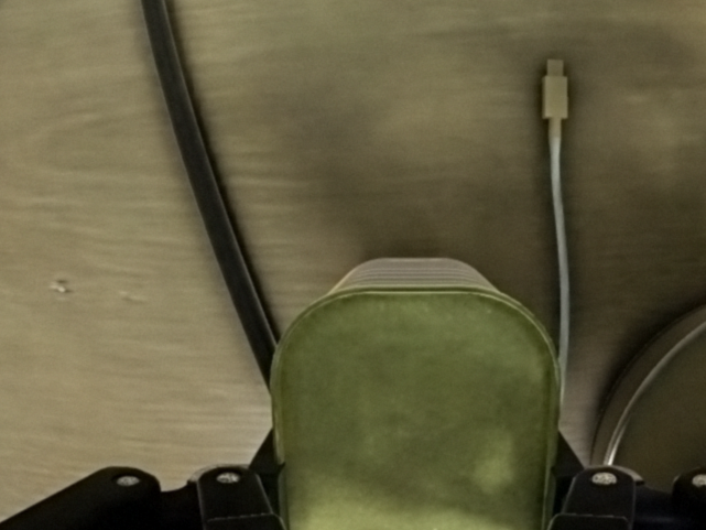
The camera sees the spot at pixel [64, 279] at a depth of 245mm.
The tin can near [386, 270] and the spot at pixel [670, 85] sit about 152mm from each other.
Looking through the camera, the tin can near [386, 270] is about 154mm away.
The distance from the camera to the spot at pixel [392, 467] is 119mm.
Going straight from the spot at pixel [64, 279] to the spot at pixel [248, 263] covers 86mm.
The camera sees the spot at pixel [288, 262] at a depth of 234mm.
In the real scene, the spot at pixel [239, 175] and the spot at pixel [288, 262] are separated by 39mm, point to point.
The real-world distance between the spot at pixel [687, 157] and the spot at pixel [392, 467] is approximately 180mm.
